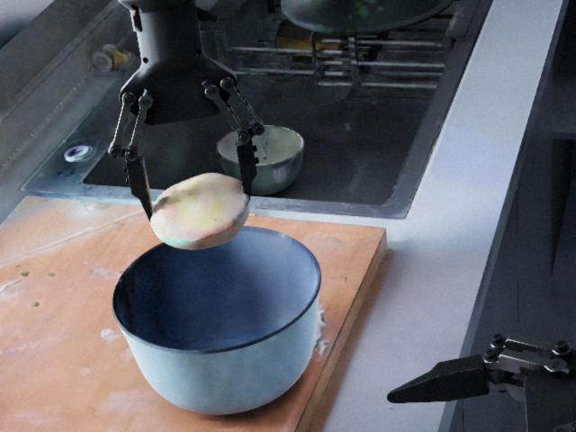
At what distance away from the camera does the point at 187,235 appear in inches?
36.25

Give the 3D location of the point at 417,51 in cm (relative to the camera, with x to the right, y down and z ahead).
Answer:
(18.5, -23.5, 168.5)

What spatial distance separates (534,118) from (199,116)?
1.916ft

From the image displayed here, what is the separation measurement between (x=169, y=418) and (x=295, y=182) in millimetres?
743

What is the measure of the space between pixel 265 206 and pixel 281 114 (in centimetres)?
60.7

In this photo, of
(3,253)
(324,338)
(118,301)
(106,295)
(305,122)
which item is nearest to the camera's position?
(118,301)

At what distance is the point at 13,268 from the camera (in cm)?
116.2

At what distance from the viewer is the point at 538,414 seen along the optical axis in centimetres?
63.9

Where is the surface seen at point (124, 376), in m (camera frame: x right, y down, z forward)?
(-0.139, 0.137, 1.004)

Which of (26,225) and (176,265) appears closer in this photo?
(176,265)

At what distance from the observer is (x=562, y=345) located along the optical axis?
2.171ft

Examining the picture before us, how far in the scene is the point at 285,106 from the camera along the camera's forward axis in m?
1.853

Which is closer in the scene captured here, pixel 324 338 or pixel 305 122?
pixel 324 338

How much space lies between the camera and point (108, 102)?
149.1 cm

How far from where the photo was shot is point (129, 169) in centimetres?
93.5

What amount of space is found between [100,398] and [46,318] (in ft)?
0.444

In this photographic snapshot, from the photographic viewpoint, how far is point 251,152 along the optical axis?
3.080 ft
